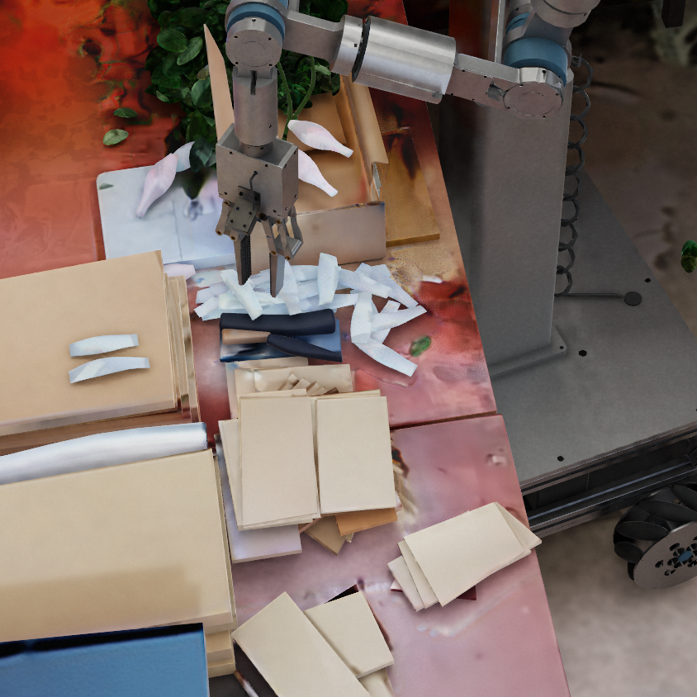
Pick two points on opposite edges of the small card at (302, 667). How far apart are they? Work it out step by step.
Physical span ≈ 7.8 cm
Edge pixels: (273, 690), (330, 646)
Span in pixels = sqrt((330 - 273)^2 + (690 - 646)^2) = 72 px
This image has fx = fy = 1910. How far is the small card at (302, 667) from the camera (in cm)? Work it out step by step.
Distance from the camera = focal length * physical span / span in pixels = 1910 * 7.8 / 72 = 206.9 cm
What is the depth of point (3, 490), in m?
2.093
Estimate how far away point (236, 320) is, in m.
2.308
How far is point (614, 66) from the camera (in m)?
3.793
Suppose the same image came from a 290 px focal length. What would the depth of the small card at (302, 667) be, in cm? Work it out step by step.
Distance from the camera = focal length * physical span / span in pixels = 290 * 7.8 / 72 = 31.4 cm
